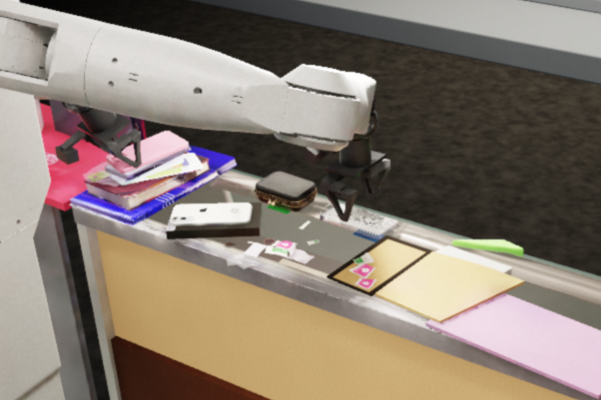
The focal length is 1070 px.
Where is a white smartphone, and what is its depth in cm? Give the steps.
Location: (189, 211)
Opposite edges: (170, 215), (251, 213)
Apparent size = sqrt((251 - 170)**2 + (215 - 213)**2) = 81 px
Actual size ~ 15.0 cm
Distance = focal length * actual size / apparent size = 1070 * 15.0 / 81 = 198.1 cm
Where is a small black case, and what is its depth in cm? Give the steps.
Location: (273, 193)
Opposite edges: (257, 181), (313, 200)
Apparent size = sqrt((313 - 257)**2 + (200 - 181)**2) = 59 px
Actual size ~ 11.6 cm
Distance = focal length * actual size / apparent size = 1070 * 11.6 / 59 = 210.4 cm
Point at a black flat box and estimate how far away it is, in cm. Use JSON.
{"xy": [172, 230], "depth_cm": 195.0}
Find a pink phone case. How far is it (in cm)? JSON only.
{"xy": [153, 144], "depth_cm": 212.0}
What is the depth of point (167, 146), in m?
2.110
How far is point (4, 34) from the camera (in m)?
1.381
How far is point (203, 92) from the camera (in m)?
1.360
